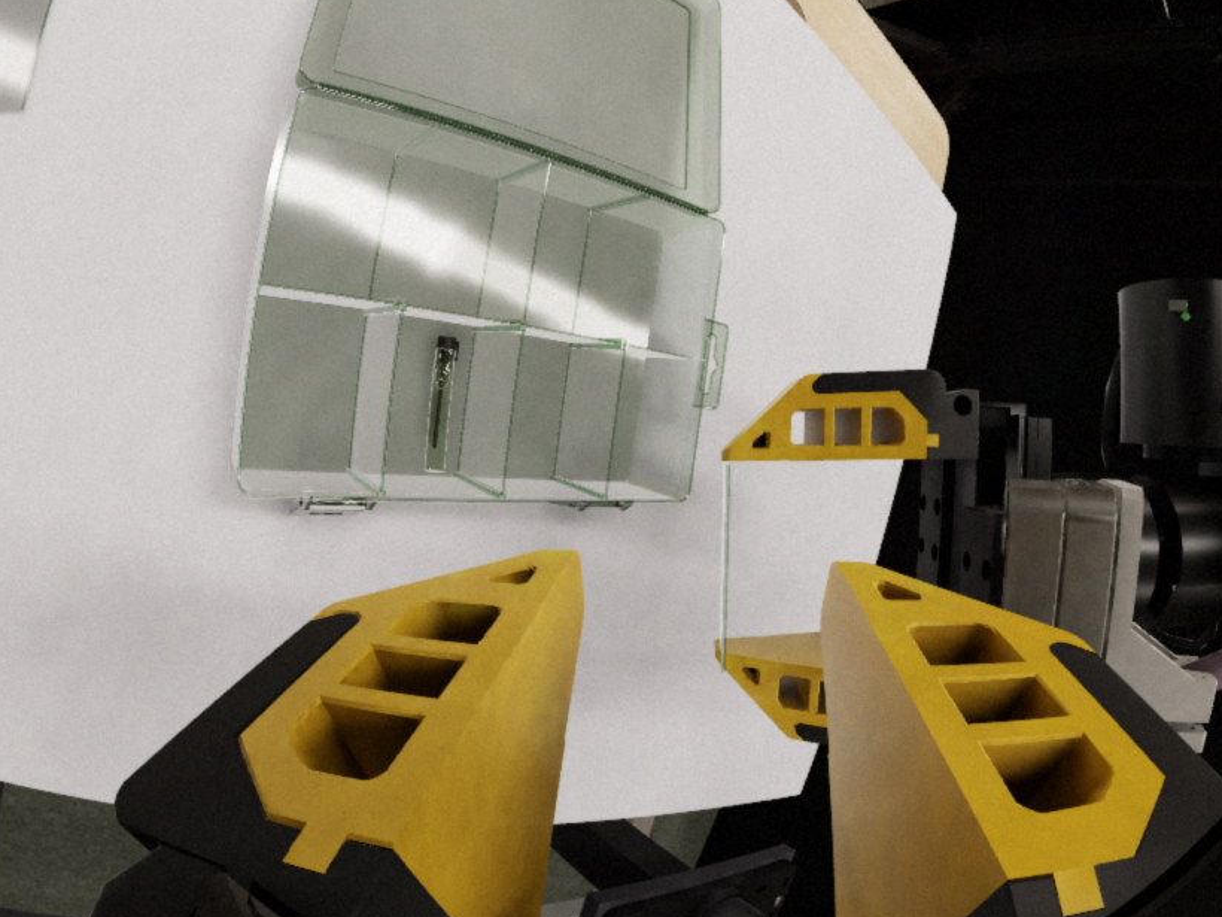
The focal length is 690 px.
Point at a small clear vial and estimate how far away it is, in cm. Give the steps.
Position in the image: (444, 388)
Opposite edges: (433, 472), (445, 349)
Apparent span = √((445 − 433)² + (472 − 349)²) = 124 px
True span ≈ 4.8 cm
Depth = focal length × true span / apparent span = 690 × 4.8 / 124 = 26.7 cm
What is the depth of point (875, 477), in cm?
50.0
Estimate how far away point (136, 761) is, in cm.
18.6
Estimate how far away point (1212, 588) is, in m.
0.185
